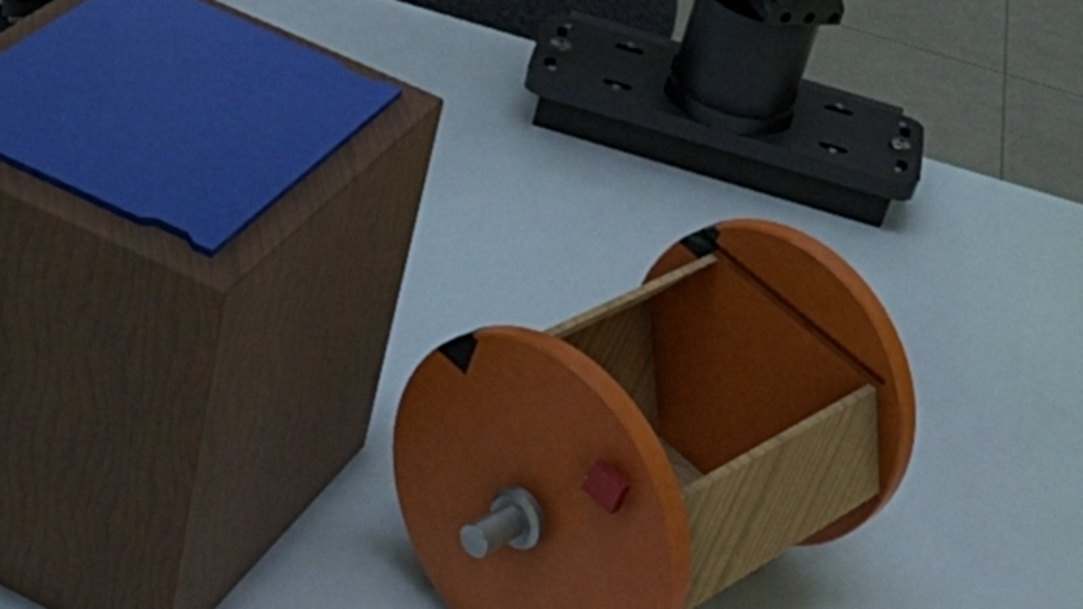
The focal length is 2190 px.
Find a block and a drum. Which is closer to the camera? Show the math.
Block: at (2, 384), depth ≈ 71.2 cm
Drum: at (651, 397), depth ≈ 87.6 cm
Comparison: 71.2 < 87.6
Closer to the camera: block
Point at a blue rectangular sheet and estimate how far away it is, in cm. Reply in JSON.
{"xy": [169, 106], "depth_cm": 71.7}
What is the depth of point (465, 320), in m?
0.949
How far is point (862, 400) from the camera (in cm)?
79.6
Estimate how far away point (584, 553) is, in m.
0.740
